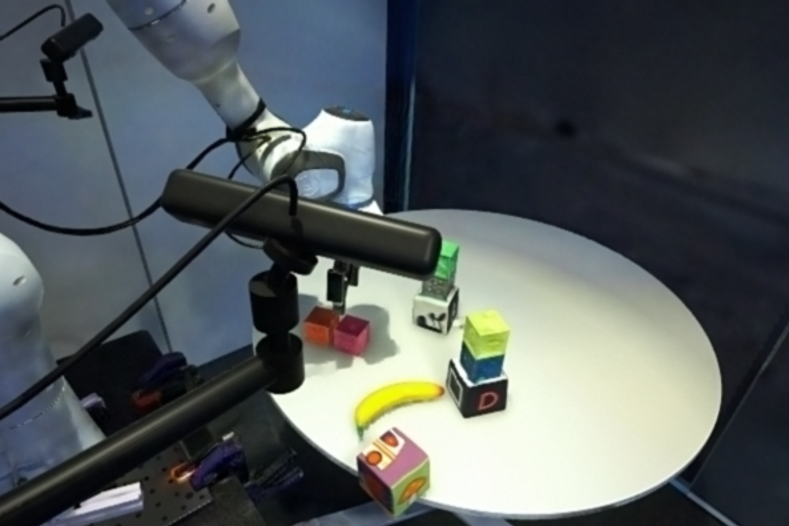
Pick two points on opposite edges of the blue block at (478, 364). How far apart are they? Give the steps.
Actual size ~ 7.5 cm
Edge pixels: (459, 359), (501, 371)
Size in pixels = sqrt((501 - 459)**2 + (371 - 359)**2) = 44 px
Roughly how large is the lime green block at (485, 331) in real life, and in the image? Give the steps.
Actual size ~ 7.5 cm
Edge pixels: (482, 311), (490, 356)
Size in pixels = sqrt((490 - 482)**2 + (356 - 311)**2) = 46 px
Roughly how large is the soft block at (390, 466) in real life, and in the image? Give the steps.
Actual size ~ 10.8 cm
Edge pixels: (371, 444), (418, 497)
Size in pixels = sqrt((418 - 371)**2 + (497 - 444)**2) = 71 px
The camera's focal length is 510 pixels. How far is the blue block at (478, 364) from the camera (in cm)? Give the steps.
Depth = focal length * actual size / size in pixels = 510 * 7.5 / 44 = 86.9 cm
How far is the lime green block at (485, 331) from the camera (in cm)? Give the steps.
Depth = focal length * actual size / size in pixels = 510 * 7.5 / 46 = 83.2 cm
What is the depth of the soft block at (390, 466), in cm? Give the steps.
Depth = focal length * actual size / size in pixels = 510 * 10.8 / 71 = 77.6 cm
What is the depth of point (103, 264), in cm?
156.0
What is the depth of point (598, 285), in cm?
124.9
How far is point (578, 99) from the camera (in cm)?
146.3
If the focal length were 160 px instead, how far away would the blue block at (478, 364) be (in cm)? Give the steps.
Depth = focal length * actual size / size in pixels = 160 * 7.5 / 44 = 27.3 cm
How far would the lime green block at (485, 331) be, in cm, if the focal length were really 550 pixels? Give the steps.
Depth = focal length * actual size / size in pixels = 550 * 7.5 / 46 = 89.7 cm
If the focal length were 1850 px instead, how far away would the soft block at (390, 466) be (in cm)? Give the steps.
Depth = focal length * actual size / size in pixels = 1850 * 10.8 / 71 = 281.4 cm
